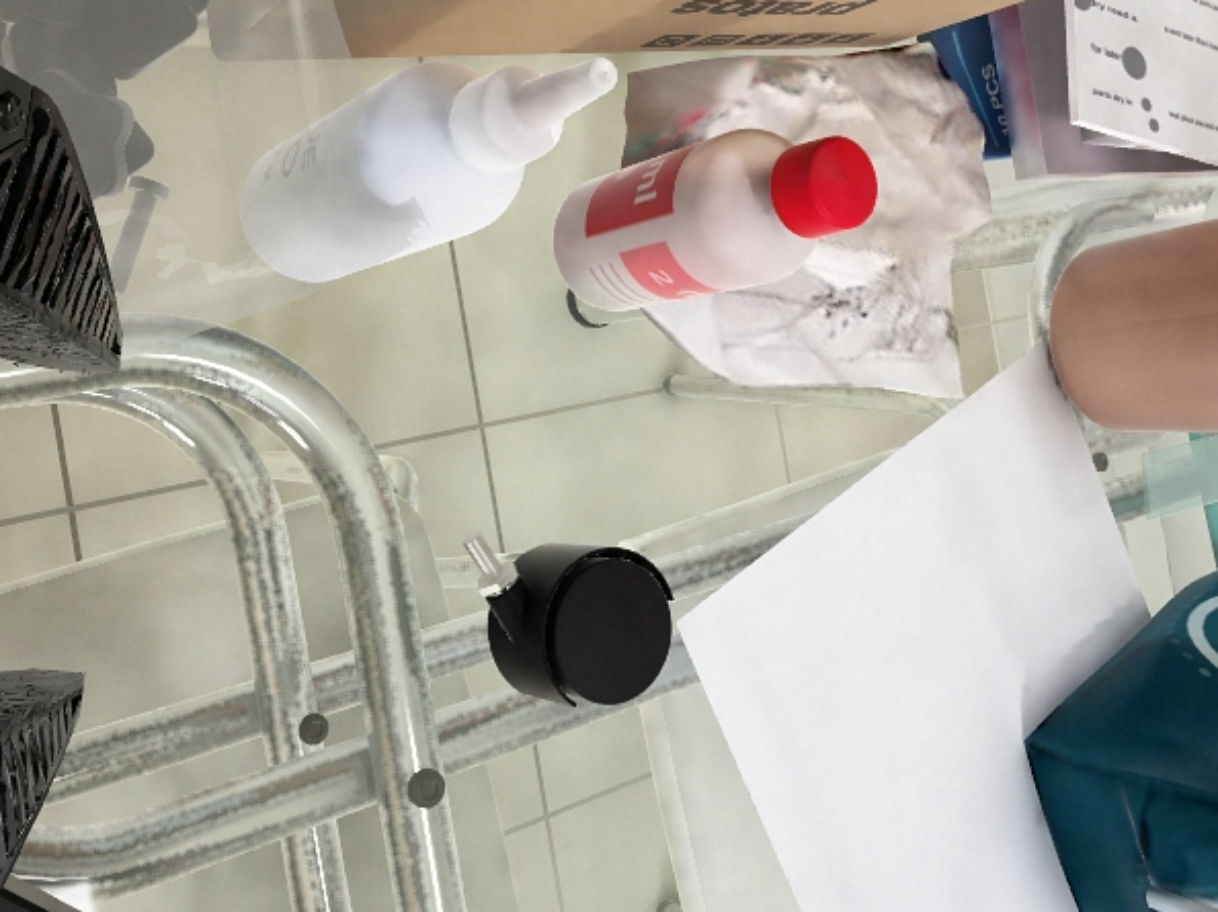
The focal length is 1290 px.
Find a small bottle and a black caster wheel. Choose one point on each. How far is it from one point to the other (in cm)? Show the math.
Small bottle: at (675, 242), depth ≈ 34.0 cm
Black caster wheel: at (544, 640), depth ≈ 33.9 cm
Difference across the image ≈ 11.0 cm
Depth difference = 34.0 - 33.9 = 0.1 cm
Distance = sqrt(difference across the image^2 + depth difference^2) = sqrt(11.0^2 + 0.1^2) = 11.0 cm
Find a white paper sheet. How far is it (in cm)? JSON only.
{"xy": [948, 556], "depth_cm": 47.0}
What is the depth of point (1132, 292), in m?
0.480
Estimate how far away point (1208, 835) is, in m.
0.422
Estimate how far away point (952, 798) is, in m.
0.458
